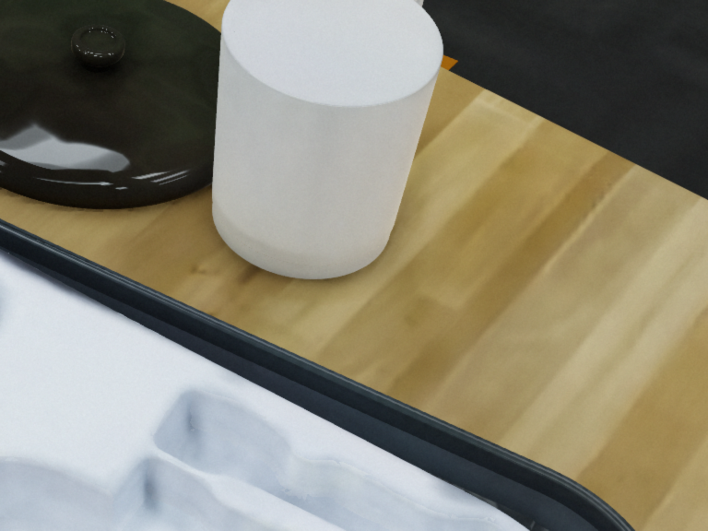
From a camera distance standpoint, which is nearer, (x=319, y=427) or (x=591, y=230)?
(x=319, y=427)

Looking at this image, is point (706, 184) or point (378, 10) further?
point (706, 184)

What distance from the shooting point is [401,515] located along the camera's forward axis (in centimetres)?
46.1

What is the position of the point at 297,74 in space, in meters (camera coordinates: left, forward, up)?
(0.018, 0.682, 0.061)

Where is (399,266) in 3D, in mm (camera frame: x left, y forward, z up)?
(-16, 744, 0)

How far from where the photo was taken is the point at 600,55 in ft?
6.865

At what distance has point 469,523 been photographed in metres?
0.459

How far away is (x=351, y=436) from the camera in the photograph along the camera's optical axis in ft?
1.536

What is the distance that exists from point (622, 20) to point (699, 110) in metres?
0.145

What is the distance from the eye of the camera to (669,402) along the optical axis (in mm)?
715

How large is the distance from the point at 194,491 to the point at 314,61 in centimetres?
26.1

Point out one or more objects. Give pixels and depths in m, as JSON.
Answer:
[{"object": "white round container", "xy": [348, 77], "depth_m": 0.684}]

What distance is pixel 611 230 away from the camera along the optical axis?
0.775 m

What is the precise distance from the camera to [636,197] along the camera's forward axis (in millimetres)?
790

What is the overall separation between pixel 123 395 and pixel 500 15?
1.688 meters

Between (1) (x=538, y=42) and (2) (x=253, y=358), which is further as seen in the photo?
(1) (x=538, y=42)

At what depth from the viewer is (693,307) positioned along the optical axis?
751 millimetres

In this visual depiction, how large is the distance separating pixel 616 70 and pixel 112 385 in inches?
65.24
